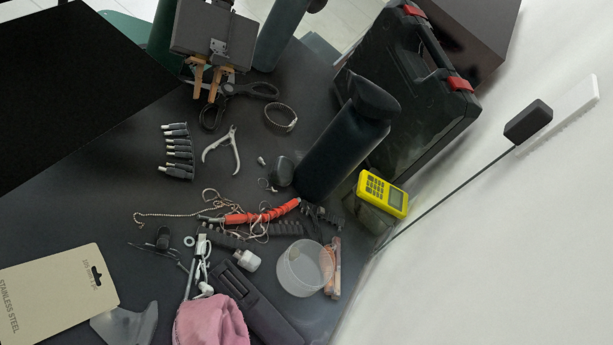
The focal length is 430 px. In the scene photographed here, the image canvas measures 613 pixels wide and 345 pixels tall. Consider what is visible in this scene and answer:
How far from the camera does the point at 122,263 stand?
0.573 m

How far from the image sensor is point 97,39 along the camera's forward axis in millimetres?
1250

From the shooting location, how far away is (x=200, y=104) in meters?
0.804

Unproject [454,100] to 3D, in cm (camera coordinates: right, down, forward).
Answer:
(25.1, -12.2, 73.6)

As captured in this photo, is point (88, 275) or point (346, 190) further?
point (346, 190)

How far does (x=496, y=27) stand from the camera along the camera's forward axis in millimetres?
1007

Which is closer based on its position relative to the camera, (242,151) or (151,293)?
(151,293)

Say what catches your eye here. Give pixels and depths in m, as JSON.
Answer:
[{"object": "dark bottle", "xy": [312, 181], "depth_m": 0.753}, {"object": "beige cardboard tag", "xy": [41, 300], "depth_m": 0.503}, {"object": "black bit holder", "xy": [234, 245], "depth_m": 0.656}, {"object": "dark-handled scissors", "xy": [228, 91], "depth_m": 0.840}]

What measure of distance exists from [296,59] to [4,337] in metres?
0.783

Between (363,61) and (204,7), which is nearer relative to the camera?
(204,7)

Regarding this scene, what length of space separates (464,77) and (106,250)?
0.795 m

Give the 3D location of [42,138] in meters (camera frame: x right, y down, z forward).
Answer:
(-0.610, -0.078, 1.000)

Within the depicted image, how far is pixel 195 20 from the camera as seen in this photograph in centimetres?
72.5

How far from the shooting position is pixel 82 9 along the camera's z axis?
129.0cm

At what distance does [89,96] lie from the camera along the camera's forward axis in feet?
3.692

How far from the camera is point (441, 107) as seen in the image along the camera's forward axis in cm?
74.3

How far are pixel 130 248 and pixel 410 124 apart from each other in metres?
0.520

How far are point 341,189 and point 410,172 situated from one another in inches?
5.72
